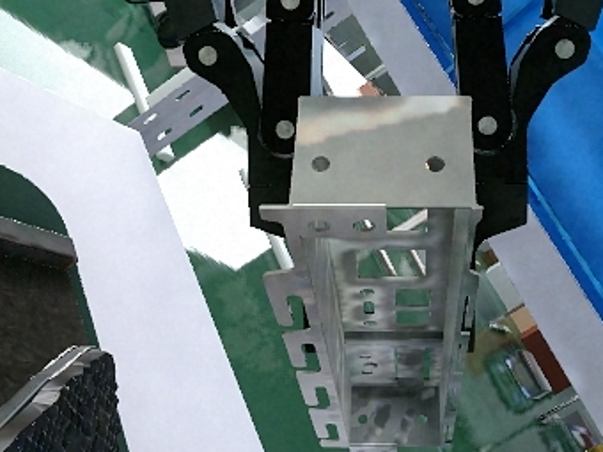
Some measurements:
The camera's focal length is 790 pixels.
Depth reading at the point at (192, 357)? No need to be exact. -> about 81 cm
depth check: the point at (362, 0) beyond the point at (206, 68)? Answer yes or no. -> yes
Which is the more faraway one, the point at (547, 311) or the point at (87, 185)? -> the point at (87, 185)
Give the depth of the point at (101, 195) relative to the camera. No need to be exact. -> about 84 cm
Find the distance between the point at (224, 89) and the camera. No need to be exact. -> about 16 cm
